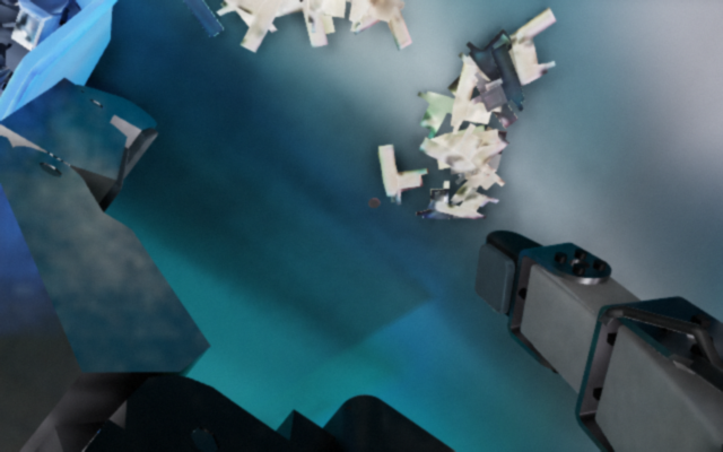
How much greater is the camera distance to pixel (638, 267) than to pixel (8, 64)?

around 0.078 metres

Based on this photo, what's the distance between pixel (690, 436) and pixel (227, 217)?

around 0.171 metres

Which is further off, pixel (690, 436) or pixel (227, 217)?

pixel (227, 217)

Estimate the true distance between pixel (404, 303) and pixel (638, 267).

around 0.108 metres

